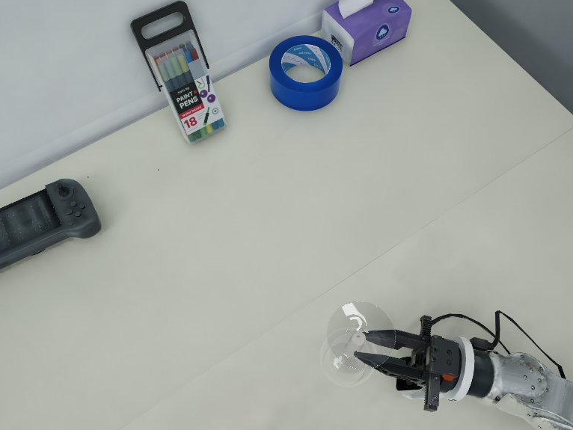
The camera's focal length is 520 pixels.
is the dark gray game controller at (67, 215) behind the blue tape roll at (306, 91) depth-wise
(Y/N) N
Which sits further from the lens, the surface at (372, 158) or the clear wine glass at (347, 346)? the surface at (372, 158)
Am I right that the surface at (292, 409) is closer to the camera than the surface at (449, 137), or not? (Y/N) Y
